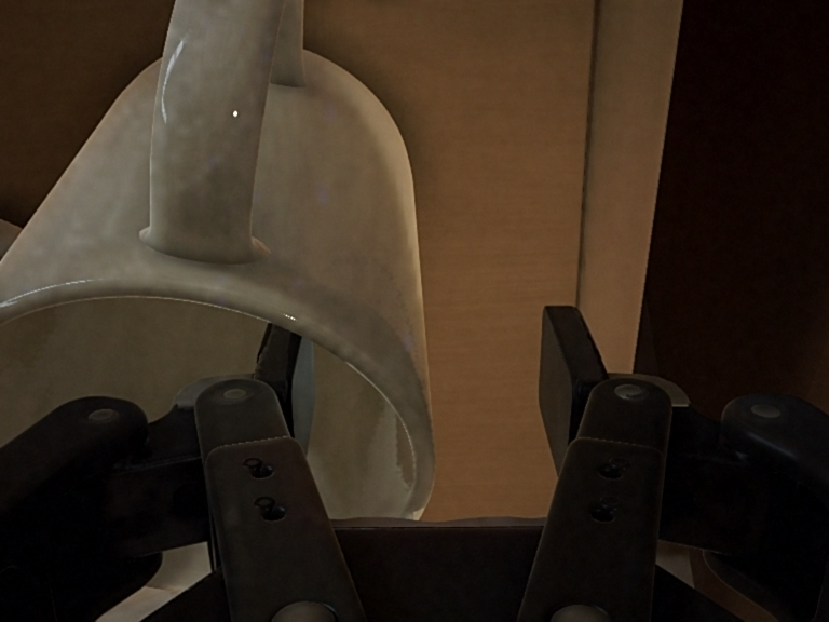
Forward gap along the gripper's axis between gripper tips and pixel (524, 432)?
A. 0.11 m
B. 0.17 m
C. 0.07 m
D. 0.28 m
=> A.
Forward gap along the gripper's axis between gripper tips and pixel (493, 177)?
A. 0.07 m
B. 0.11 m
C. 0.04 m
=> A.
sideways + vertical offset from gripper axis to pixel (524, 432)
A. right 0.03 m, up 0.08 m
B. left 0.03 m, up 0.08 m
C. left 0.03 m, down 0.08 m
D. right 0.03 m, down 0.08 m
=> D.
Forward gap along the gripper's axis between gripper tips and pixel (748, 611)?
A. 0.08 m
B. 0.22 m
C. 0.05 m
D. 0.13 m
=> B.
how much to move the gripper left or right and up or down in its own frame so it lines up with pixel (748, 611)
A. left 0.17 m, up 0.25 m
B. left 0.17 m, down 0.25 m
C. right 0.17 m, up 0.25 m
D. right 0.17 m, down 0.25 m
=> D.
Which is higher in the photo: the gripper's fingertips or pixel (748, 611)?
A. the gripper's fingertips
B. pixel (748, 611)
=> A.
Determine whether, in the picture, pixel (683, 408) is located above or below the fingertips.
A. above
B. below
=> B.
